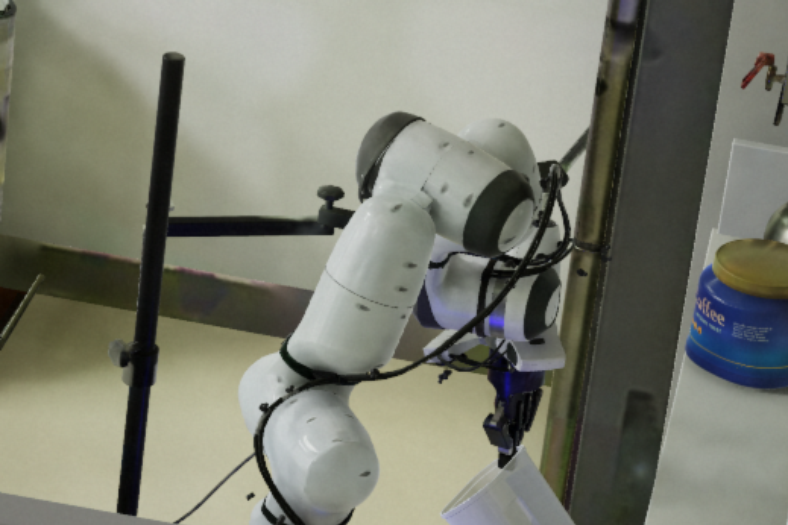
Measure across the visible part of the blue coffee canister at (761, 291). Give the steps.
Actual size: about 21.8 cm
Edges: (742, 385), (772, 240)
Apparent size = sqrt((772 - 742)^2 + (385 - 240)^2) = 148 px
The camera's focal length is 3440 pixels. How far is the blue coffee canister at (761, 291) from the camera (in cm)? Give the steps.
Distance = focal length * actual size / apparent size = 3440 * 21.8 / 148 = 506.7 cm
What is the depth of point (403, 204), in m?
3.848
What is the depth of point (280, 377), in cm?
393.6
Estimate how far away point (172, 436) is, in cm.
614.5
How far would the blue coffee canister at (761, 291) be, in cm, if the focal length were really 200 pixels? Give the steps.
Distance = focal length * actual size / apparent size = 200 * 21.8 / 148 = 29.5 cm
